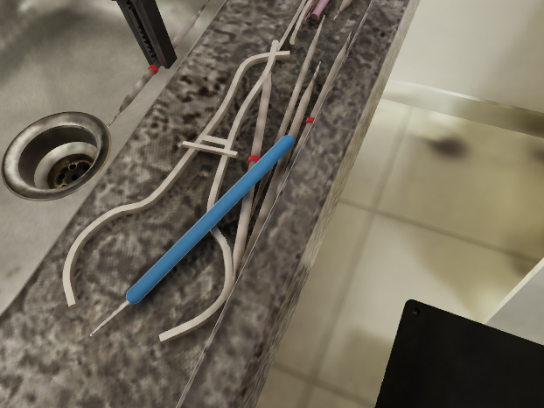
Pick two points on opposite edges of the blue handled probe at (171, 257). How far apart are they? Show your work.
Physical span ≈ 12.1 cm
Endpoints: (103, 326), (292, 137)
Span in pixels = √((292 - 103)² + (326 - 137)²) = 267 px
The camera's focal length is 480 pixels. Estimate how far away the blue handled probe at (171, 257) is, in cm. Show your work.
Depth = focal length × physical span / span in pixels = 480 × 12.1 / 267 = 21.8 cm
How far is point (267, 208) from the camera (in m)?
0.226
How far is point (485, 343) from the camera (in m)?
0.734
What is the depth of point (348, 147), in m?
0.227
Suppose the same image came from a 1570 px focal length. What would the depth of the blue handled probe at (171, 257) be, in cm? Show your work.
Depth = focal length × physical span / span in pixels = 1570 × 12.1 / 267 = 71.1 cm
